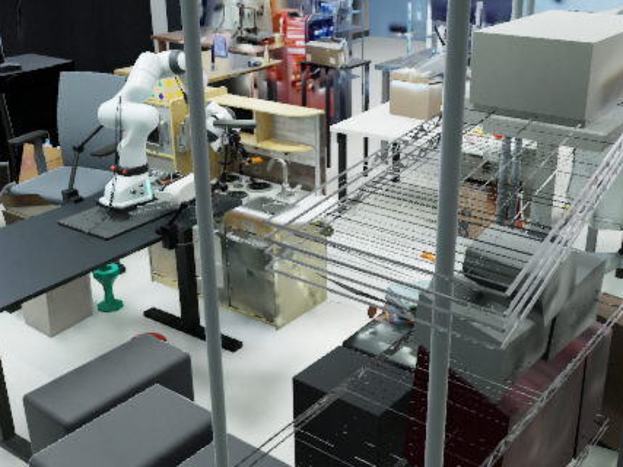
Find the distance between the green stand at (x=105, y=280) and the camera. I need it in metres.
3.93 metres
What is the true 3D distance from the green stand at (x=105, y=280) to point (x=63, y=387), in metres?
1.28 metres
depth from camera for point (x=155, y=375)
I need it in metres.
2.77 metres
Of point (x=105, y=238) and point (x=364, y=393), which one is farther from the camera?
point (x=105, y=238)
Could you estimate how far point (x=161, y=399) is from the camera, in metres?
2.66 metres
